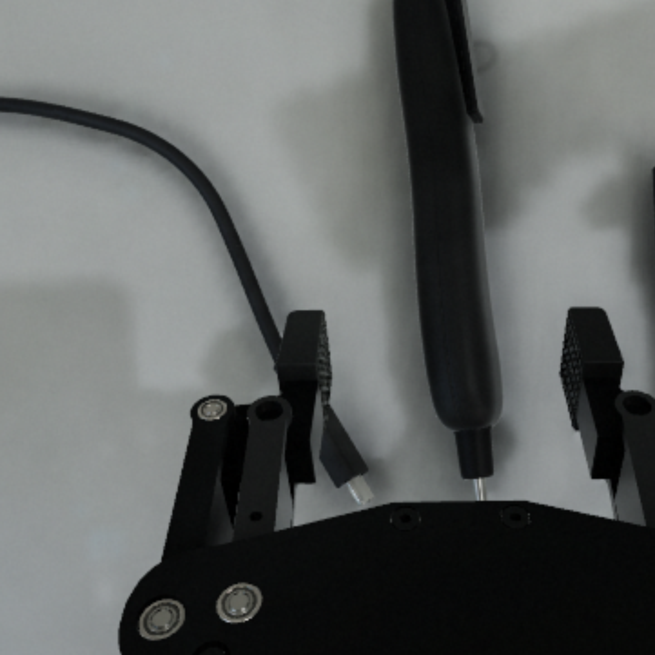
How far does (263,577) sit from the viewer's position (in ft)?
0.36

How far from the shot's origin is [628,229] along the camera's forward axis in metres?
0.21

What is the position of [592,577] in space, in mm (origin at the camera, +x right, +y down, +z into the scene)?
(36, 34, 104)

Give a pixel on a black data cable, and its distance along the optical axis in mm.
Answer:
(77, 117), 235 mm

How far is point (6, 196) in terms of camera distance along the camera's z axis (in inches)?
9.82

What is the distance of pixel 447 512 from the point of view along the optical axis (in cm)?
11.5

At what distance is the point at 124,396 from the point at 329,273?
0.223 feet

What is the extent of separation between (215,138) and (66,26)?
64mm

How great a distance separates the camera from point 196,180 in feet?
0.75

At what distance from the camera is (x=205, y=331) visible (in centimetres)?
22.9

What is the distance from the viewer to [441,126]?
196 millimetres

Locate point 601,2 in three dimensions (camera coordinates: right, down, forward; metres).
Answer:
(0.079, -0.094, 0.217)

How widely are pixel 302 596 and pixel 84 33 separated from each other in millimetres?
207

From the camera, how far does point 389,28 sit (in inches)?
9.07
